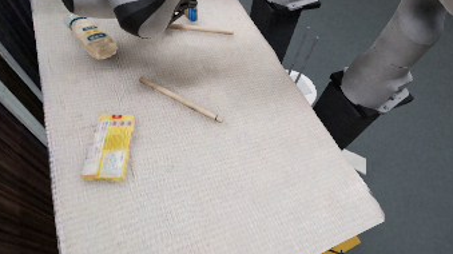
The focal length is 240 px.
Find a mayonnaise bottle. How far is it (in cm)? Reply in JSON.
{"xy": [83, 28], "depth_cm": 61.4}
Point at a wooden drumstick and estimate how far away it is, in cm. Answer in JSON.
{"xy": [169, 92], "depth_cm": 59.2}
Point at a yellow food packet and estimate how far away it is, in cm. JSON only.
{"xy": [119, 134], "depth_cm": 50.5}
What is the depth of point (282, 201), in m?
0.514
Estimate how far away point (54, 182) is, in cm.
45.6
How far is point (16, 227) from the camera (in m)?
0.592
